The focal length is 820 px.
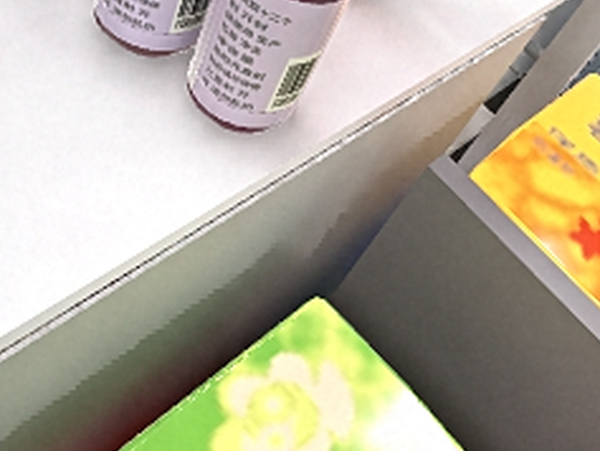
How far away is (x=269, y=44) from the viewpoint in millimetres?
409

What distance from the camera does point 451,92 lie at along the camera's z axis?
0.63 meters

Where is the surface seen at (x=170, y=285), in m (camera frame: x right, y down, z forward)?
(-0.069, 0.030, 0.493)

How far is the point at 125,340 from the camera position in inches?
20.41

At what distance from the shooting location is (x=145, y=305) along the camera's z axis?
0.49 meters

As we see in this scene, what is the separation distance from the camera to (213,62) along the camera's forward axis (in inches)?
17.20

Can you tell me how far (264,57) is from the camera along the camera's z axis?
417 mm

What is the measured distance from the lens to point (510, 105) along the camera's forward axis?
2.894ft

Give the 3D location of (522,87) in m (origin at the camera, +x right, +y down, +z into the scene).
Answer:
(0.246, -0.153, 0.857)

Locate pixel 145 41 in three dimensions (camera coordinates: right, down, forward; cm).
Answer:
(-8.3, -10.5, 46.8)

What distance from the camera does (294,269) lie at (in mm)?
733

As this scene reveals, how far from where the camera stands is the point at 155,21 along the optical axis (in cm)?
45.4
